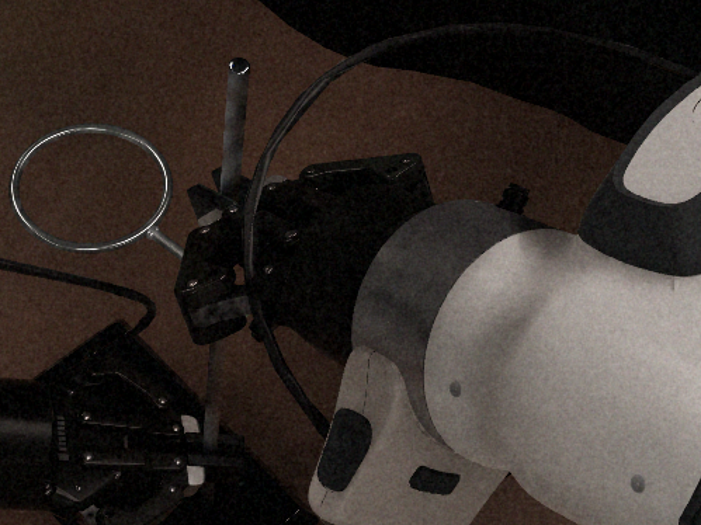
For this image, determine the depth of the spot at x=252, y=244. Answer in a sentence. In camera coordinates, the spot at x=252, y=244 has a depth of 25.9in.
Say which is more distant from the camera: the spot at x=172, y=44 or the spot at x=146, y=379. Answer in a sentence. Given the spot at x=172, y=44 and the spot at x=146, y=379, the farther one from the lens is the spot at x=172, y=44.
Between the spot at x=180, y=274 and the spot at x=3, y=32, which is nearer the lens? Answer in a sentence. Looking at the spot at x=3, y=32 and the spot at x=180, y=274, the camera sits closer to the spot at x=180, y=274.
